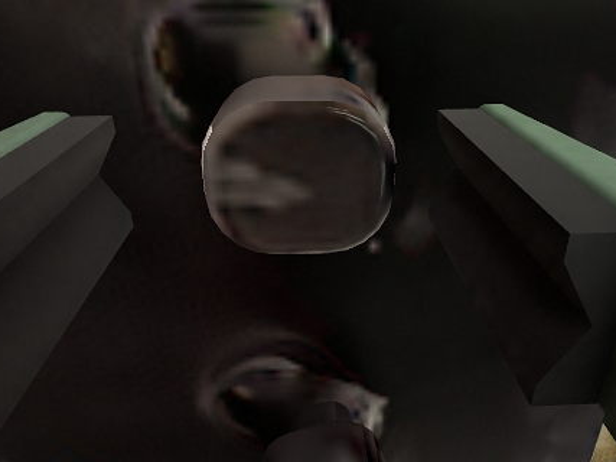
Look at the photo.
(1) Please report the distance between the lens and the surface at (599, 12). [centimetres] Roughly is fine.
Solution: Around 11 centimetres.
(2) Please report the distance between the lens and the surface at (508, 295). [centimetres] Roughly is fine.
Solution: Around 7 centimetres.
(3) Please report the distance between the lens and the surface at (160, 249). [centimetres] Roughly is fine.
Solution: Around 13 centimetres.
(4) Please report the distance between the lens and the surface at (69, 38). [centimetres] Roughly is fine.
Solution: Around 11 centimetres.
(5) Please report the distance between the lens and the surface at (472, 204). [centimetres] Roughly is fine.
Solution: Around 8 centimetres.
